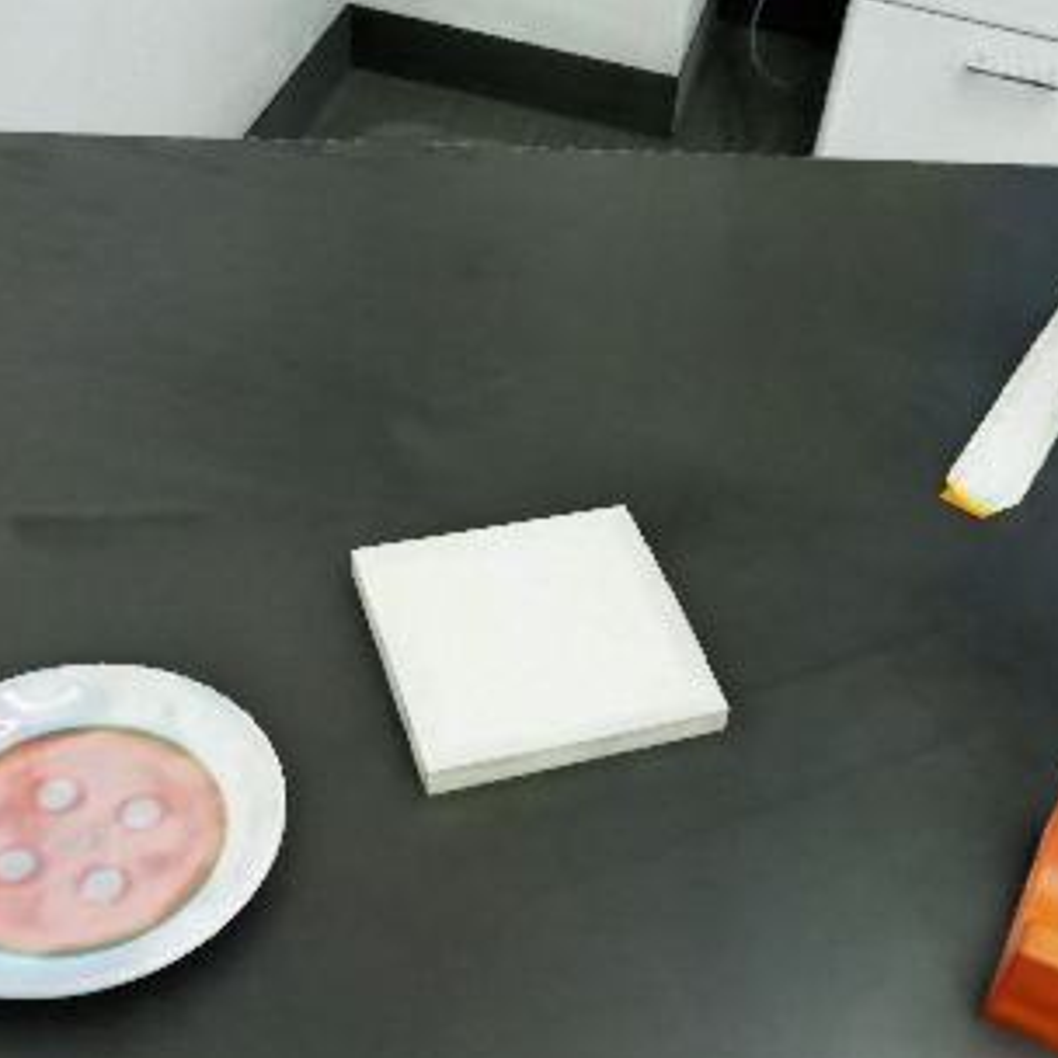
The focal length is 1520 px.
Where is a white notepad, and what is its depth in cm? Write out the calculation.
Pixel: (562, 617)
Edges: (386, 674), (678, 608)
Span in pixels = √((678 − 386)² + (674 − 608)²) = 299 px
Physical span ≈ 7.8 cm
Distance = focal length × physical span ÷ span in pixels = 1520 × 7.8 ÷ 299 = 39.7 cm
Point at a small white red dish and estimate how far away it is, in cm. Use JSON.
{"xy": [12, 854], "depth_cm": 33.0}
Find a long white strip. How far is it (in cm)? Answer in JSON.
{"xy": [1007, 464], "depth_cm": 48.0}
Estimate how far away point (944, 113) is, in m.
1.92
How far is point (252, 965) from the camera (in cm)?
32.5
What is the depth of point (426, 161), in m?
0.56
